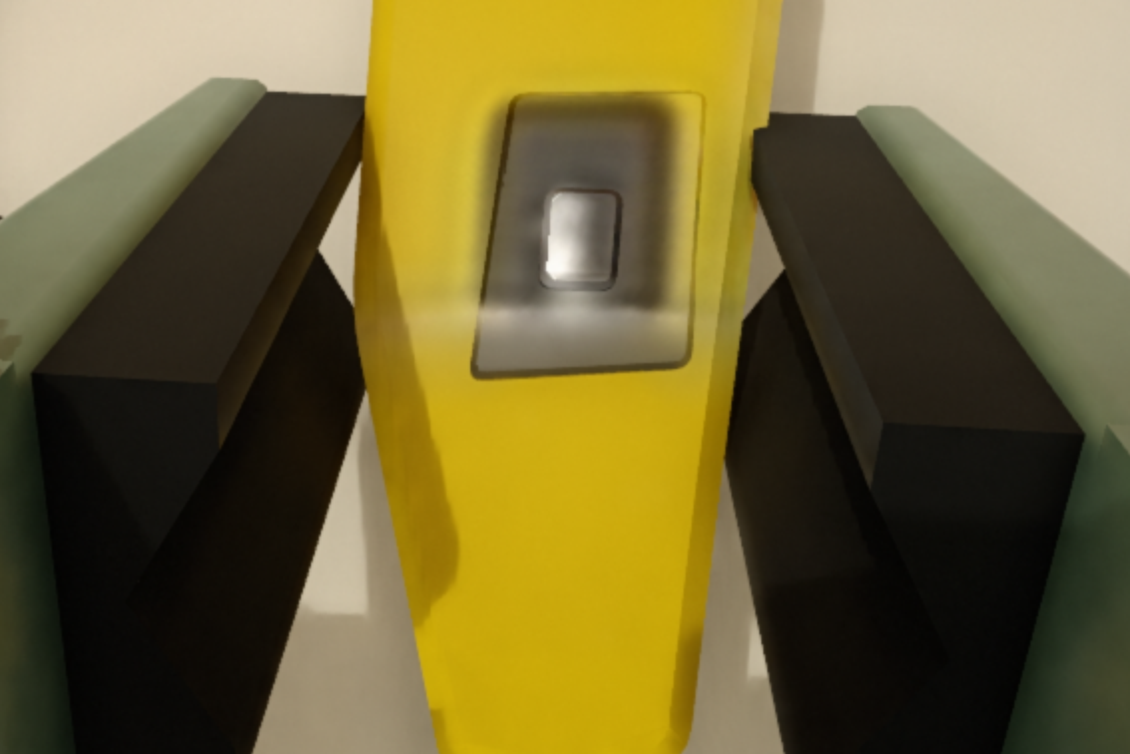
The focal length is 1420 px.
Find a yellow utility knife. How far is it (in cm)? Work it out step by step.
Location: (570, 565)
Endpoints: (356, 222), (751, 247)
Apparent size = sqrt((751 - 356)^2 + (247 - 222)^2) = 396 px
Physical size ≈ 2.6 cm
Distance = focal length * physical size / apparent size = 1420 * 2.6 / 396 = 9.3 cm
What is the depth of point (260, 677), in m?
0.070
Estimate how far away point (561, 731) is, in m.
0.095
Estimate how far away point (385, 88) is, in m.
0.095
